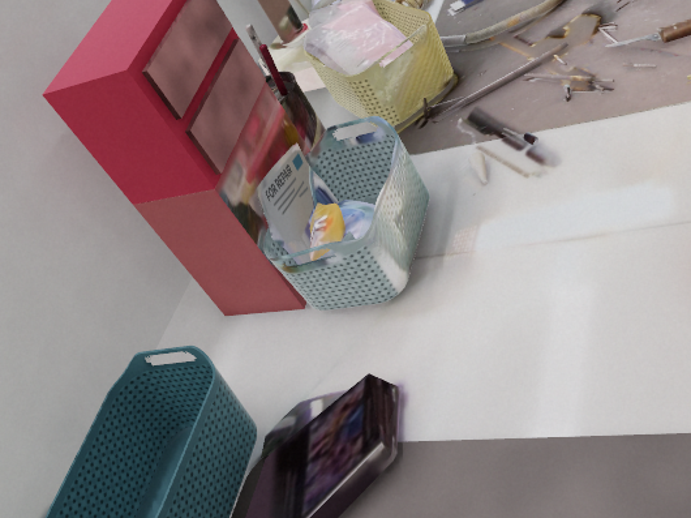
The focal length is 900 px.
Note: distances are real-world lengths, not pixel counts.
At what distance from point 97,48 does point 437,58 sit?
0.363 m

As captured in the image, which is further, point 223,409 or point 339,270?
point 339,270

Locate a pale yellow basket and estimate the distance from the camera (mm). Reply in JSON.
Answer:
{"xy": [420, 77], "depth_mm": 925}

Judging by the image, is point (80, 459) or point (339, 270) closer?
point (80, 459)

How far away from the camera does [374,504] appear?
62.0 cm

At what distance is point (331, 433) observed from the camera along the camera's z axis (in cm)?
65.2

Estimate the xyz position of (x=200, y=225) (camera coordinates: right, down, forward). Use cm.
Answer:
(-12.3, -2.9, 76.1)

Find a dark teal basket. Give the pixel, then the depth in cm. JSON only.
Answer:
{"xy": [185, 465], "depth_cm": 63.0}

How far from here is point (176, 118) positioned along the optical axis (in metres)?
0.690

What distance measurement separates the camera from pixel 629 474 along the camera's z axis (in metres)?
0.547

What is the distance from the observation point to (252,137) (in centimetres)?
78.3

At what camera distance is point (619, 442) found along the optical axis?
0.565 meters

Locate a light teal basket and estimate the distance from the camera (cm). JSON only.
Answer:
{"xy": [331, 281], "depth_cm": 74.5}

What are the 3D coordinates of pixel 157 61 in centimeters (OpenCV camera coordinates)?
(-14.1, -14.8, 67.4)

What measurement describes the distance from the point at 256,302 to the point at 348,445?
223 mm

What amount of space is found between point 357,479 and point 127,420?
216mm

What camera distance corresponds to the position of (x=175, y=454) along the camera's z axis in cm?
74.9

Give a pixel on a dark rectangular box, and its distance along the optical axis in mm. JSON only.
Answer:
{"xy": [347, 461], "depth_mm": 629}

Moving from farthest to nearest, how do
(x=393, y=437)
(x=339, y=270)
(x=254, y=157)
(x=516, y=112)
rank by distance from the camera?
(x=516, y=112) > (x=254, y=157) > (x=339, y=270) > (x=393, y=437)

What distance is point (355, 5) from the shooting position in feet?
3.293

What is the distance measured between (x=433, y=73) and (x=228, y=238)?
308 mm

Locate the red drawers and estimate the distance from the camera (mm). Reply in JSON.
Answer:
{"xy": [189, 93], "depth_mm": 703}
